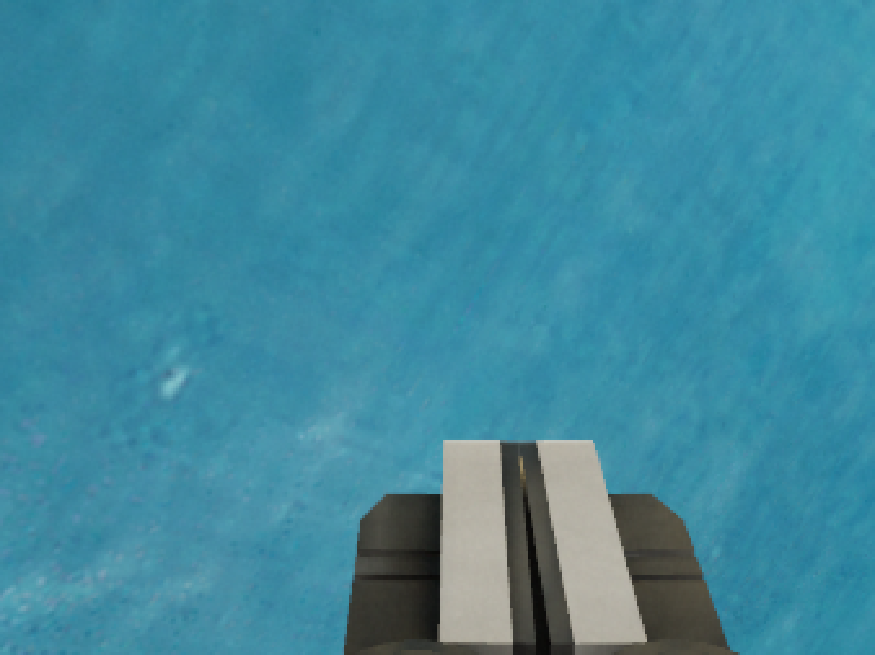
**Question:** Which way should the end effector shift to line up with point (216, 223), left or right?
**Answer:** I'm going with left.

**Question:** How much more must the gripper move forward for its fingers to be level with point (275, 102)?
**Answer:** Approximately 20.7 centimetres.

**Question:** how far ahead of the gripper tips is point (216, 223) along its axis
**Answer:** I'd say 20.3 centimetres.

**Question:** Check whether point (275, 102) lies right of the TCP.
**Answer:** No

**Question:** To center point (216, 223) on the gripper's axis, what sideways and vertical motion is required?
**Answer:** Move the gripper 5.4 centimetres to the left and 2.7 centimetres down.

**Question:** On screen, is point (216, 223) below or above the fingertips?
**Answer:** In the image, point (216, 223) is above the fingertips.

